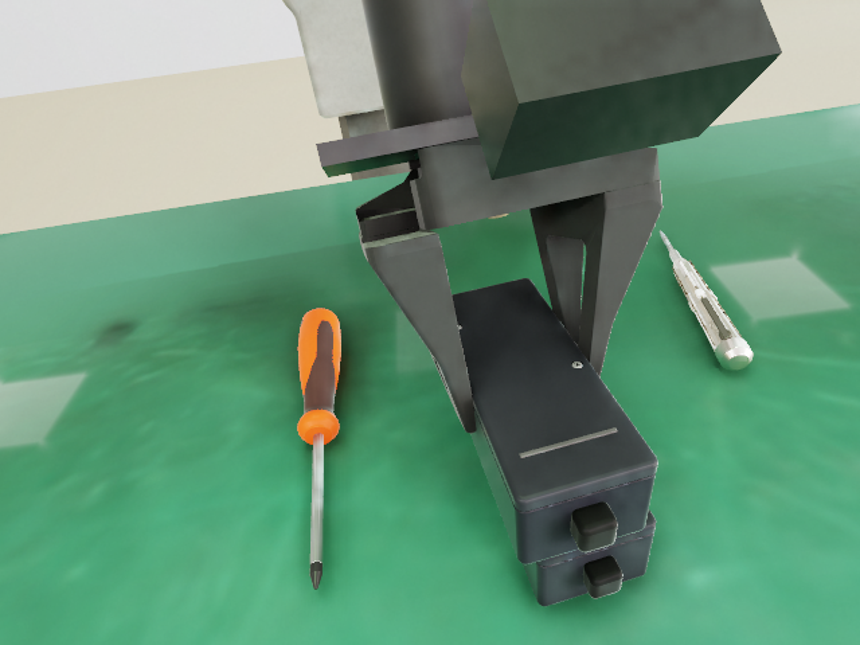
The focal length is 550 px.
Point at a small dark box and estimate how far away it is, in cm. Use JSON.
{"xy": [622, 515], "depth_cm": 16.5}
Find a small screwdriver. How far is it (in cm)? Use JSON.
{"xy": [708, 319], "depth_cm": 29.4}
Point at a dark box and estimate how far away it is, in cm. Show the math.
Location: (598, 566)
Edge pixels: (532, 588), (648, 559)
Size in pixels = √((648 - 532)² + (588 - 559)²) = 120 px
Real size ≈ 4.3 cm
Depth = focal length · real size / size in pixels = 550 · 4.3 / 120 = 19.7 cm
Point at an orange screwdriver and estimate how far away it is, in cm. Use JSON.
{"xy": [321, 378], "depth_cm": 28.2}
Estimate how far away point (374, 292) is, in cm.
37.4
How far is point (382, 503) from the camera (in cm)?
24.1
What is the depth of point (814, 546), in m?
0.20
